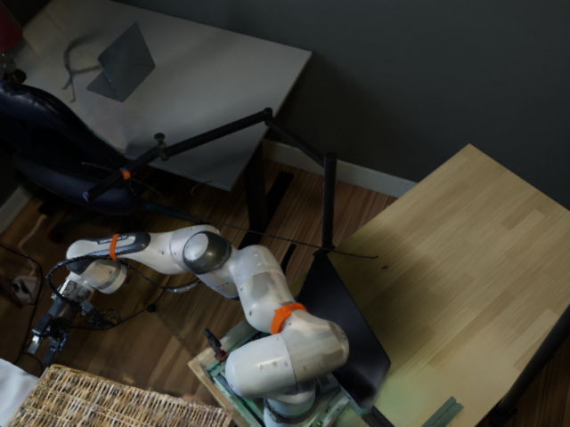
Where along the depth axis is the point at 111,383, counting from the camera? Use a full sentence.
From the viewpoint of this photo, the point at 111,383 is 1.19 metres away.
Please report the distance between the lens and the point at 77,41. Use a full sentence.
The point at 77,41 lies at roughly 2.54 metres from the camera.
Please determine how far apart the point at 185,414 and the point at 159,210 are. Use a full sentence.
The straight-line distance between the point at 185,414 and the point at 159,210 is 1.73 metres.
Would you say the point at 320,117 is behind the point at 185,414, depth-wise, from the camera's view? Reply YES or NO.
YES.
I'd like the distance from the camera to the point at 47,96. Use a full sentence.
The distance from the camera to the point at 47,96 is 2.03 metres.
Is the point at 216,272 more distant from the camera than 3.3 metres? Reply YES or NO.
NO.
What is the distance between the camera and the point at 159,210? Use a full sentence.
The point at 159,210 appears at a camera distance of 2.81 metres.
